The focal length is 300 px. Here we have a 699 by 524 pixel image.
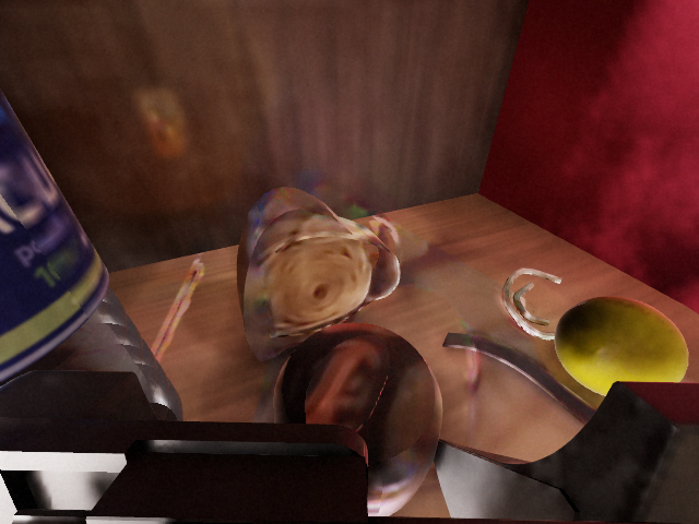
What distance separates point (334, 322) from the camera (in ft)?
0.728

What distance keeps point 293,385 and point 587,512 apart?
0.335 feet

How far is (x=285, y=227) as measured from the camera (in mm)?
168

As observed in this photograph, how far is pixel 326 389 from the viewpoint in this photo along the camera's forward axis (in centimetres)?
12.7

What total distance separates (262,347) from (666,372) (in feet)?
0.761

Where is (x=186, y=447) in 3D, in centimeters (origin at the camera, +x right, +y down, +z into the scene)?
(-2.1, 2.3, 3.8)

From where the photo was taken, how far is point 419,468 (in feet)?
0.384

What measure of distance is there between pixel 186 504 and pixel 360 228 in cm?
18.6

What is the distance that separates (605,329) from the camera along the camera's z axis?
0.171 m

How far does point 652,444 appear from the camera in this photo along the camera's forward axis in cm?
4.6

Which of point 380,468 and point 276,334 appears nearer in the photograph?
point 380,468

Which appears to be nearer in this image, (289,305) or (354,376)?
(354,376)

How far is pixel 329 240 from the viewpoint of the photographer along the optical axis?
0.184m

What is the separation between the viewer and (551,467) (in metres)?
0.068

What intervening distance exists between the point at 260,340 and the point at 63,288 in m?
0.123

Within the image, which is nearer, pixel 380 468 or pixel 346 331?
pixel 380 468

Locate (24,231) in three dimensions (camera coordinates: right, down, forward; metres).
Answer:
(-0.090, -0.008, 0.084)
